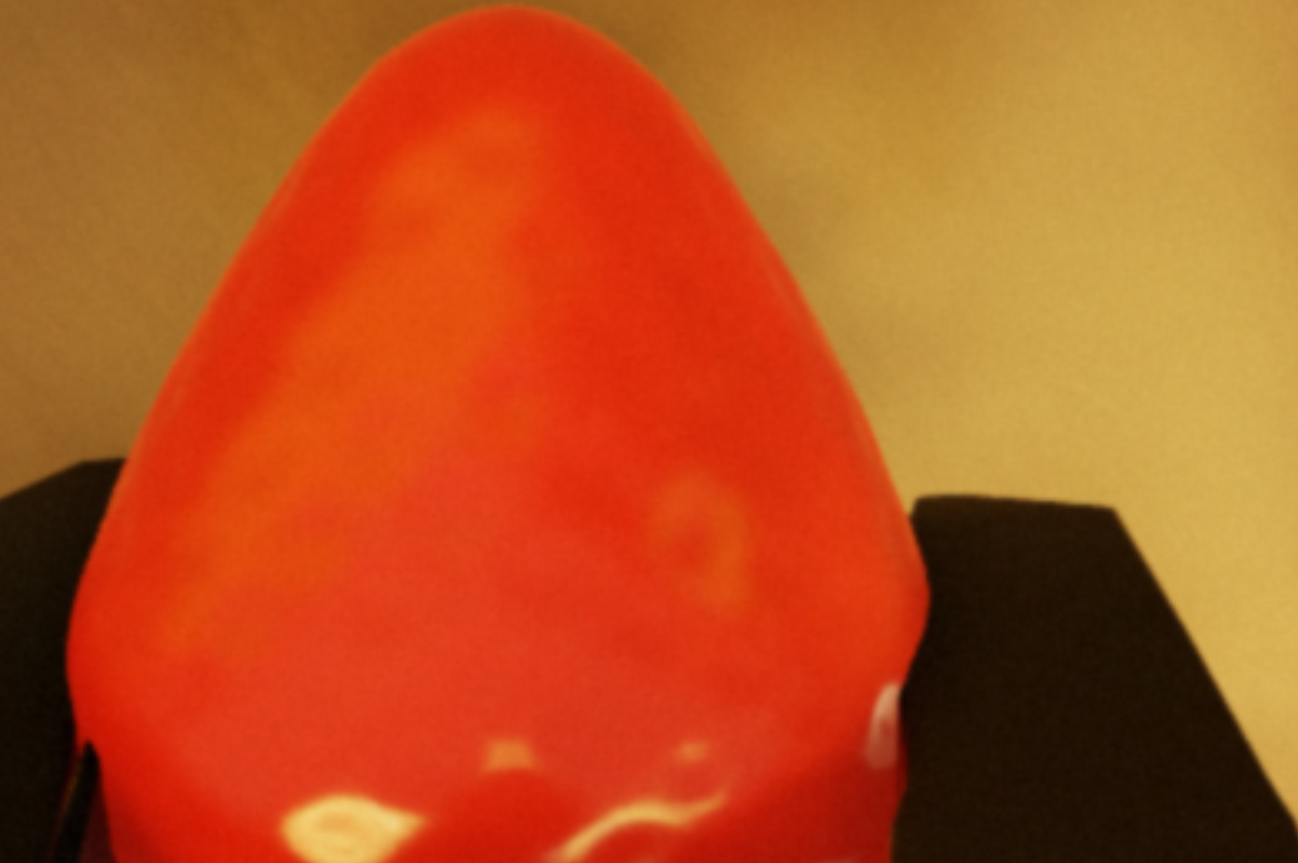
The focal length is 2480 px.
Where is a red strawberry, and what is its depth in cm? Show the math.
Location: (323, 665)
Endpoints: (103, 768), (855, 392)
Span in pixels = √((855 - 103)² + (768 - 392)²) = 841 px
Actual span ≈ 3.7 cm
Distance from the camera = focal length × actual span / span in pixels = 2480 × 3.7 / 841 = 10.9 cm
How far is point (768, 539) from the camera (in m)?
0.104
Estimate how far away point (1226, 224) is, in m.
0.148
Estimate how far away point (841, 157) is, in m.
0.145
